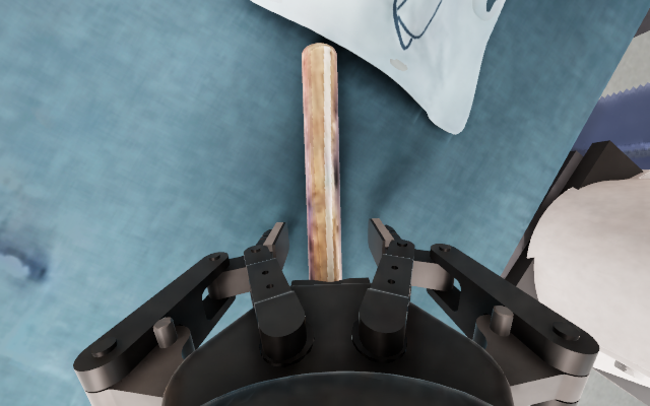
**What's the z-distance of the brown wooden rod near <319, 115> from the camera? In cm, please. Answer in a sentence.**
The brown wooden rod near <319, 115> is at a depth of 14.0 cm.

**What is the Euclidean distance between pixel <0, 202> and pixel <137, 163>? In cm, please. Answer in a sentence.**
distance from pixel <0, 202> to pixel <137, 163> is roughly 8.6 cm

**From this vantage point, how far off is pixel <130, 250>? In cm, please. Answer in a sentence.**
Looking through the camera, pixel <130, 250> is about 15.4 cm away.

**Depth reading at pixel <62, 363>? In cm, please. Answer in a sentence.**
The picture puts pixel <62, 363> at a depth of 15.3 cm.

